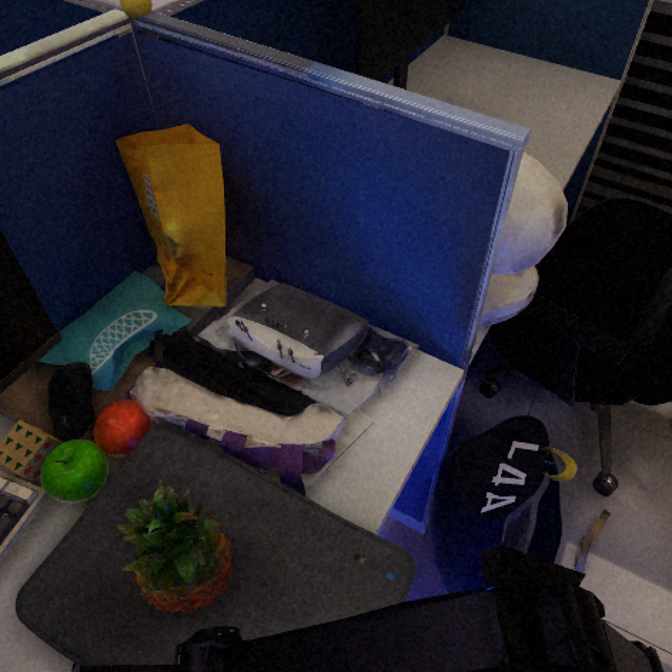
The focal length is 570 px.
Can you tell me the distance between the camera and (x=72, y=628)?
2.374ft

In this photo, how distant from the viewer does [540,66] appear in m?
1.702

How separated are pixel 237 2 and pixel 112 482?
0.818 m

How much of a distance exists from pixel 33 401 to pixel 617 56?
1743 millimetres

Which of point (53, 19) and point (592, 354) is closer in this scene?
point (53, 19)

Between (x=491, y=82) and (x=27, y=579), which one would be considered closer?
(x=27, y=579)

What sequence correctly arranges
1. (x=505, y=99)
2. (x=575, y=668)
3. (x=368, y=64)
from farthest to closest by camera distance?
(x=505, y=99), (x=368, y=64), (x=575, y=668)

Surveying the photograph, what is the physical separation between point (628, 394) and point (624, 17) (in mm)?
1091

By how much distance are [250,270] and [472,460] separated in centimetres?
61.5

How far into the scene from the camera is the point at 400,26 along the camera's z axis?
1.165m

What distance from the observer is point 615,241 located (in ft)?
5.144

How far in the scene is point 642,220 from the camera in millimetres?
1626

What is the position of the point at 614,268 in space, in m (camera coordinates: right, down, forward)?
(0.761, -0.183, 1.502)

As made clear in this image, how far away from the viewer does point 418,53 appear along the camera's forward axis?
5.701 ft

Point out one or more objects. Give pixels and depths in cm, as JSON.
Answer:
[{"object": "clear pouch", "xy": [348, 395], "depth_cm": 91.1}, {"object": "black cloth bag", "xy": [240, 373], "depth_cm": 90.9}, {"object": "yellow bag", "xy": [166, 197], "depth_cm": 88.8}, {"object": "white bag", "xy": [286, 448], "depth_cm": 83.9}]

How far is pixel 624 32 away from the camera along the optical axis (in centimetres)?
155.0

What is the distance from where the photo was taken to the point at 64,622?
2.385 ft

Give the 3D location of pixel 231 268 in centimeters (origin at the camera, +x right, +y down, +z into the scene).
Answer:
(-19.4, -12.8, 109.3)
